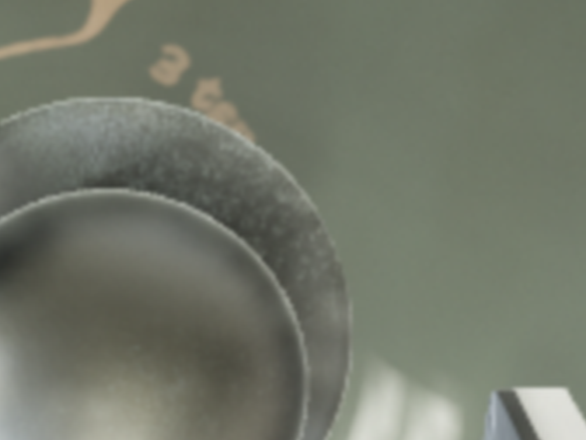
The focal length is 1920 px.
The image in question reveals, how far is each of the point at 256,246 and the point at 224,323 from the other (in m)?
0.023

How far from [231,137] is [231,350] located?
0.103 feet

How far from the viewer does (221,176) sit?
23.1cm

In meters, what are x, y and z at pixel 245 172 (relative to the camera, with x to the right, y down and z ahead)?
(-0.006, -0.006, 0.232)

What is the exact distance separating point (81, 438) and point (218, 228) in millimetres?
28

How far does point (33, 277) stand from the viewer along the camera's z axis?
208 mm

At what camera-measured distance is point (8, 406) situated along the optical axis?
21.0 centimetres

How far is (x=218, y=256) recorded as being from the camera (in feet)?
0.695

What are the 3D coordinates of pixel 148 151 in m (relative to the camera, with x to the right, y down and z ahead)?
(-0.017, -0.008, 0.229)

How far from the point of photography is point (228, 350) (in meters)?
0.211

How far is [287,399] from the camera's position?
216 millimetres

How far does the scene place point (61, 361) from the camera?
0.683ft

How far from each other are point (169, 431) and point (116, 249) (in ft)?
0.068

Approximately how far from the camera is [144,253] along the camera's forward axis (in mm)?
209

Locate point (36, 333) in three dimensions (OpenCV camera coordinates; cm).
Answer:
(-2.8, 1.2, 20.8)

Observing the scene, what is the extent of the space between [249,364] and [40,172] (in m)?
0.037

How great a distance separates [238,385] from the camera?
0.212 meters
